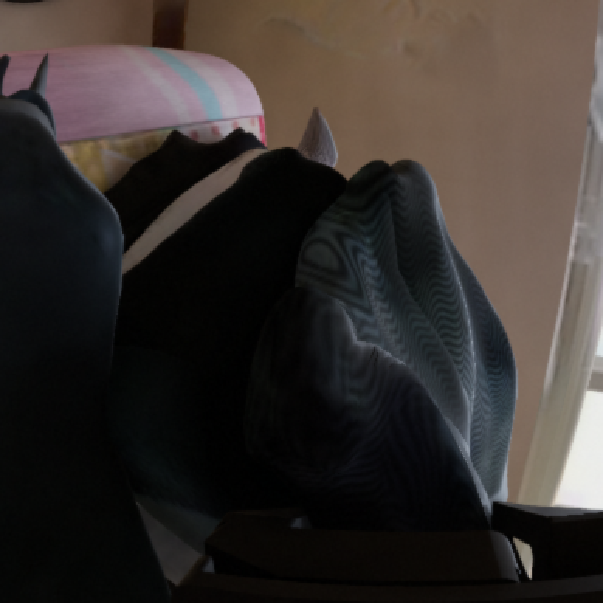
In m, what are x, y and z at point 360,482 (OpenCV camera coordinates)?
(0.014, 0.047, 0.135)

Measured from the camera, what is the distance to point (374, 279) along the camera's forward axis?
19.3 cm

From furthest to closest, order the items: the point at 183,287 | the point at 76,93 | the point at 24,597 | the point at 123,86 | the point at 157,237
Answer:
the point at 123,86, the point at 76,93, the point at 157,237, the point at 183,287, the point at 24,597

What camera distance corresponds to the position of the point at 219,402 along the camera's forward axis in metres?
0.144

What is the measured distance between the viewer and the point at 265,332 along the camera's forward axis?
0.125 metres

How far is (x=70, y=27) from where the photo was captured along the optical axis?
78.1 cm

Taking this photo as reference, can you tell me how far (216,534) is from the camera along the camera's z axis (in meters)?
0.120

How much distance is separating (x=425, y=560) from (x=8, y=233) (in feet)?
0.358

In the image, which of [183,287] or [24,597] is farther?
[183,287]

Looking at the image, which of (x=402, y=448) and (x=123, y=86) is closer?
(x=402, y=448)

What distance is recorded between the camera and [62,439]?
129mm

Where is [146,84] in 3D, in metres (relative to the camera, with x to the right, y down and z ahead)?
(-0.109, -0.141, 0.337)

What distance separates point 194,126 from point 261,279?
0.223 meters

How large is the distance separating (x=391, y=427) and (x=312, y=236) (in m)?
0.079

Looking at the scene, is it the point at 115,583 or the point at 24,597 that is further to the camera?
the point at 115,583

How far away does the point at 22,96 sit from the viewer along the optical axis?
5.22 inches

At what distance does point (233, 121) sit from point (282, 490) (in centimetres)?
30.2

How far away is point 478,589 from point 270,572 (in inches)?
1.74

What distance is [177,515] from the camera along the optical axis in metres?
0.172

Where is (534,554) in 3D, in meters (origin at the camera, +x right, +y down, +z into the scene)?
(0.058, 0.069, 0.124)

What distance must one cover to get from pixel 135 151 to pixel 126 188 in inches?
1.77

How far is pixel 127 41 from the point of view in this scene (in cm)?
90.2

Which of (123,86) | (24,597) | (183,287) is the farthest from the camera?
(123,86)
